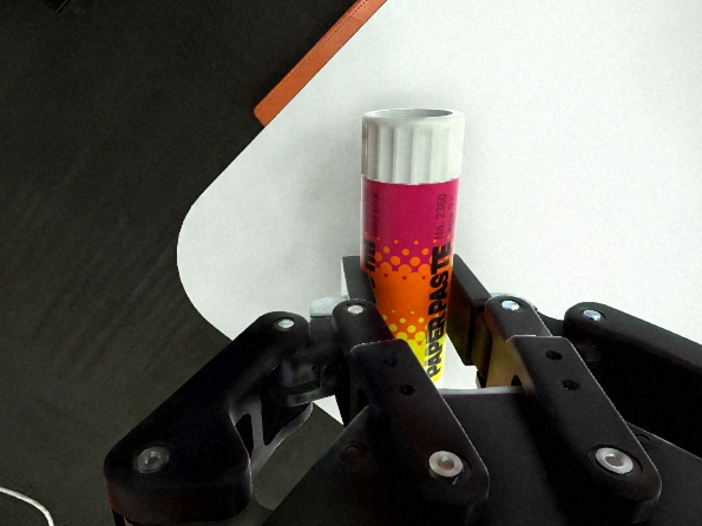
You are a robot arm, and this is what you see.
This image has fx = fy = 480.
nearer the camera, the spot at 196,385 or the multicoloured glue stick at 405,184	the spot at 196,385
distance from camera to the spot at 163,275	0.861 meters
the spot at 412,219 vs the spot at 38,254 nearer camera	the spot at 412,219
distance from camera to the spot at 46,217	0.799 meters
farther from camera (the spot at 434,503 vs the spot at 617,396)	the spot at 617,396
